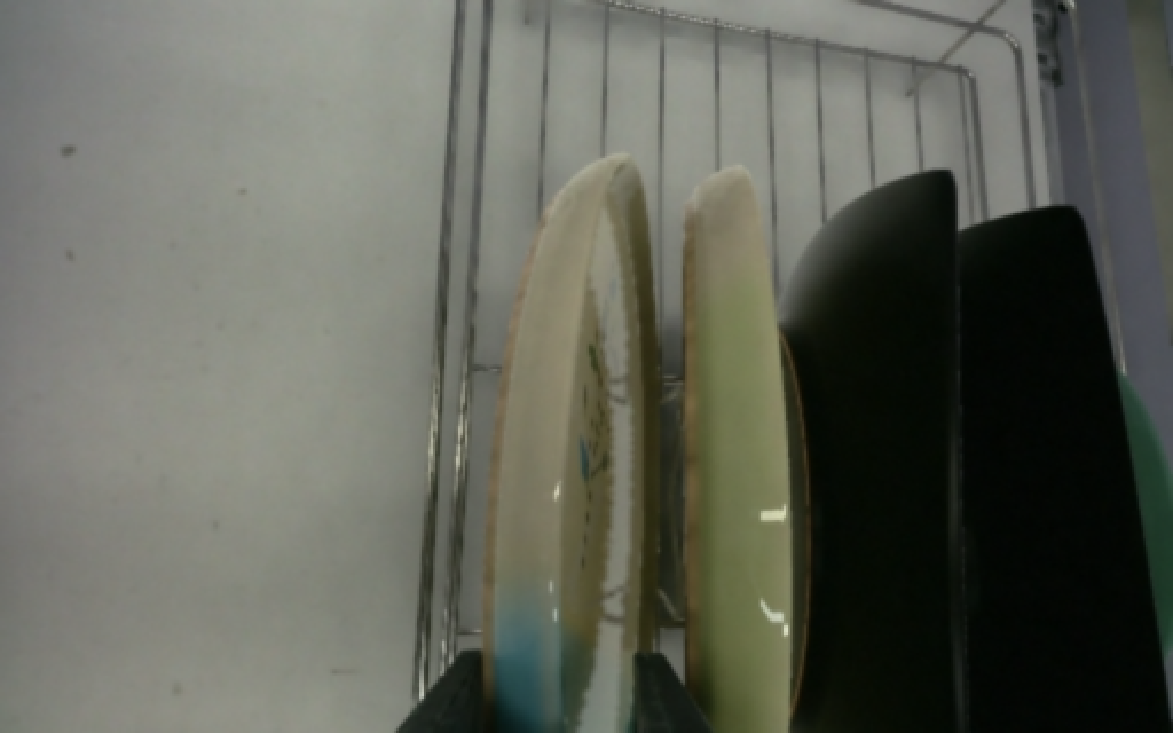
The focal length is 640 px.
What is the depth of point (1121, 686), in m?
0.123
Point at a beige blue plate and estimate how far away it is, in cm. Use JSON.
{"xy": [567, 665], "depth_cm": 12.8}
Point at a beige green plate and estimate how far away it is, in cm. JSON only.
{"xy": [750, 422], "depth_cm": 10.7}
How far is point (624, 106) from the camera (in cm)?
34.6
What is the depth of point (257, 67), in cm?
30.4
